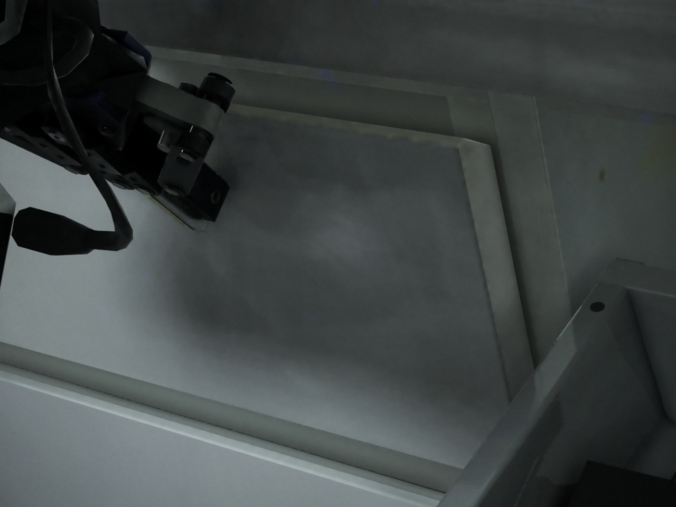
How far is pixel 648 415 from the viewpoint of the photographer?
593 millimetres

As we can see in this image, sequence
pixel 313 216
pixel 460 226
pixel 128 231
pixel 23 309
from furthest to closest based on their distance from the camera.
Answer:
pixel 23 309, pixel 313 216, pixel 460 226, pixel 128 231

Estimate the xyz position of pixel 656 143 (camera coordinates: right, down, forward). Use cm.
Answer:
(12.3, -4.3, 63.2)

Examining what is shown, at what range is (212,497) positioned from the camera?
0.770 metres

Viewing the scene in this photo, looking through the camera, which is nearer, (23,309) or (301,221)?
(301,221)

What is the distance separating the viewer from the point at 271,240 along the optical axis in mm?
629

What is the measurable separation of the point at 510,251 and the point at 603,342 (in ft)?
0.162

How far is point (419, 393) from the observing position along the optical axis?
637 millimetres

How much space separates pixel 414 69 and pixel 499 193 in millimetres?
70

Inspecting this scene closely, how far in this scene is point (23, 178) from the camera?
2.282ft

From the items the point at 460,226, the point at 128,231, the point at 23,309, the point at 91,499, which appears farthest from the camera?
the point at 91,499

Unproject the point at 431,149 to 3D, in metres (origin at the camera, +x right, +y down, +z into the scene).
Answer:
(0.032, -0.035, 0.552)

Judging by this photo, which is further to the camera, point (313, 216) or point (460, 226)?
point (313, 216)

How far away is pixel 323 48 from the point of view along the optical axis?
547mm

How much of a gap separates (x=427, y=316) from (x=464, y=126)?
78 mm

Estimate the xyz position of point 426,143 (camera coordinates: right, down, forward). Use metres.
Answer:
(0.030, -0.037, 0.552)

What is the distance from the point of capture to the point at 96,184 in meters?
0.386

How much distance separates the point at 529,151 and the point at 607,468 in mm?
109

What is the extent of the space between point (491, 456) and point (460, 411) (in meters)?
0.107

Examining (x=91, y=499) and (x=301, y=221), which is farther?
(x=91, y=499)

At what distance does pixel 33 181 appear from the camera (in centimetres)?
69.3

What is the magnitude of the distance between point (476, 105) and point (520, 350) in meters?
0.102

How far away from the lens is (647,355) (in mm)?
590
